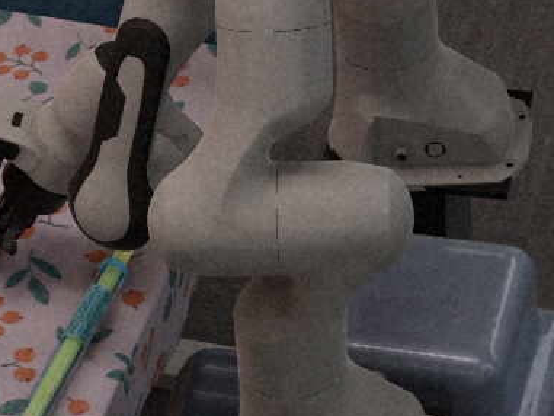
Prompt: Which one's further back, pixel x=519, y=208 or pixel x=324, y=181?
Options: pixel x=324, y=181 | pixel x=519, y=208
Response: pixel x=519, y=208

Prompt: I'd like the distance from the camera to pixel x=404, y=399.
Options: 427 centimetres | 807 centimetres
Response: 427 centimetres

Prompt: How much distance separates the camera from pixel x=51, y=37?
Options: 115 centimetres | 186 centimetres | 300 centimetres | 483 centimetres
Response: 483 centimetres

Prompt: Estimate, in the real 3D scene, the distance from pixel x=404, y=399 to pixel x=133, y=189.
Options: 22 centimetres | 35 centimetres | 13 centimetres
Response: 35 centimetres

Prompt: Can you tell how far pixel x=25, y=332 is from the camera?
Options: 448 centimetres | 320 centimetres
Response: 448 centimetres

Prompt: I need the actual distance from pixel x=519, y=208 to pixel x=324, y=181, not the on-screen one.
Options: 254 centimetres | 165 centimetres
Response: 165 centimetres

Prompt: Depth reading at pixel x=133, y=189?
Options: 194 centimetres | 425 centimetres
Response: 425 centimetres

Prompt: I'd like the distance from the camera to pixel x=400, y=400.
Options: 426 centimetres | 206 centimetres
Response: 426 centimetres

